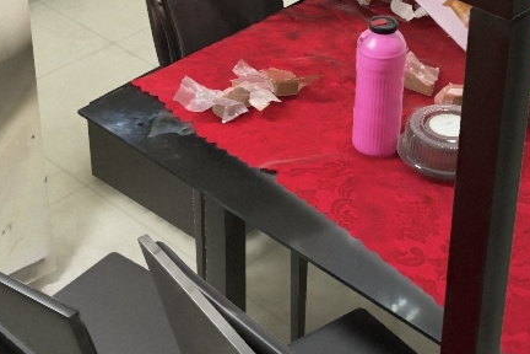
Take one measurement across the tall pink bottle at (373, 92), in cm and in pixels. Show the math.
Real size ≈ 9.5 cm
Endpoints: (355, 91), (402, 95)
Apparent size = √((402 - 355)² + (95 - 91)²) = 47 px
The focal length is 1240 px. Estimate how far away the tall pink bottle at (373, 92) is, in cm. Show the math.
Distance = focal length · real size / apparent size = 1240 · 9.5 / 47 = 250.6 cm
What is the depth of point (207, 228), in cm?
294.1
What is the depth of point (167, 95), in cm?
279.4
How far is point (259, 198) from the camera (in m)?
2.48
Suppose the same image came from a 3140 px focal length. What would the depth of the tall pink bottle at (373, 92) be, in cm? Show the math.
Distance = focal length · real size / apparent size = 3140 · 9.5 / 47 = 634.7 cm
